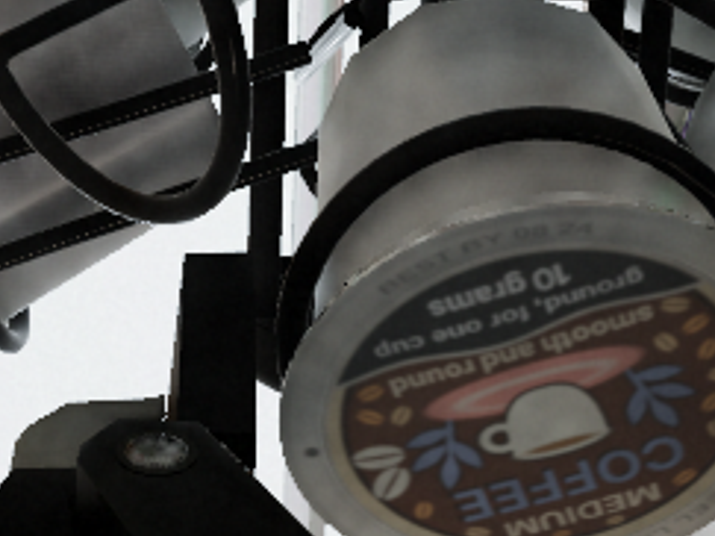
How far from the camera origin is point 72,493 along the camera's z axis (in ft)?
0.415

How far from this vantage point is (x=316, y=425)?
162 mm

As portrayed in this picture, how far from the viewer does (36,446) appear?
0.437ft

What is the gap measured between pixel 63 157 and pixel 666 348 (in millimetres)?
75

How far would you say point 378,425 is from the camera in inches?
6.37

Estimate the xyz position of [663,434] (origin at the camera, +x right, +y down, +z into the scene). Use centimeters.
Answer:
(2.9, 1.6, 16.5)

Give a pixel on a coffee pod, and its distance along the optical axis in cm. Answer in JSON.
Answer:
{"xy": [601, 366], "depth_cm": 15.8}

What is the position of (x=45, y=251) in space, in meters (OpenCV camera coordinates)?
(-0.040, -0.002, 0.217)

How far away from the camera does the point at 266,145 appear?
222mm

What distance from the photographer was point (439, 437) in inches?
6.42

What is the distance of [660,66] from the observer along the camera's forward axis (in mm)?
247

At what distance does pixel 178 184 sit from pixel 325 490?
0.072m

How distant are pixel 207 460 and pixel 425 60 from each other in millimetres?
67

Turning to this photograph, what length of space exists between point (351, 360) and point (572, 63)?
0.041 metres

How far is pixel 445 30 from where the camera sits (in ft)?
0.588
